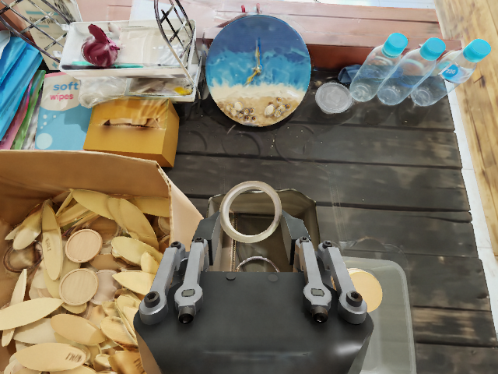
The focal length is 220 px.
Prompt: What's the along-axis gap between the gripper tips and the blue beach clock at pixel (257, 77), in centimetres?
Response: approximately 29.1 centimetres

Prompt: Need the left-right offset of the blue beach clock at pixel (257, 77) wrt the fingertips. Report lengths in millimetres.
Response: 15 millimetres right

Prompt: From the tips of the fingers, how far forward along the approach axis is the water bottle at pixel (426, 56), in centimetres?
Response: approximately 23.1 centimetres

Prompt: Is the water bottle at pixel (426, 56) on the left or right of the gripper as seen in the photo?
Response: right

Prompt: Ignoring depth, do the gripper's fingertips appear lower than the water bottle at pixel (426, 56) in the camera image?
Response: yes

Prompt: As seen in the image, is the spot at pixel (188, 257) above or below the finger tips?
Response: below

